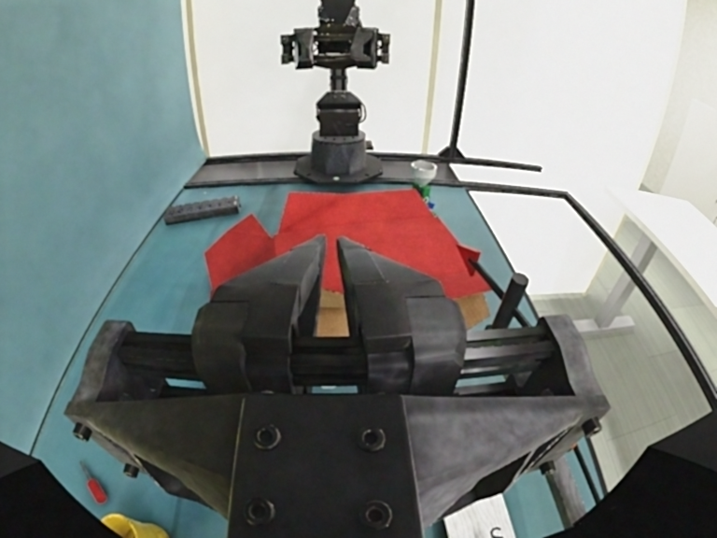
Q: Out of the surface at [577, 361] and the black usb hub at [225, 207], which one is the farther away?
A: black usb hub at [225, 207]
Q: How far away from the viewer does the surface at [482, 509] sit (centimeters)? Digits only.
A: 24.3
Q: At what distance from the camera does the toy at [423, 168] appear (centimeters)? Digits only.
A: 62.6
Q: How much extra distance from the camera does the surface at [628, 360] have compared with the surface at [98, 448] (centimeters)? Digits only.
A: 93.7
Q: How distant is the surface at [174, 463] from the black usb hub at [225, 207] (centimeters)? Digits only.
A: 65.2
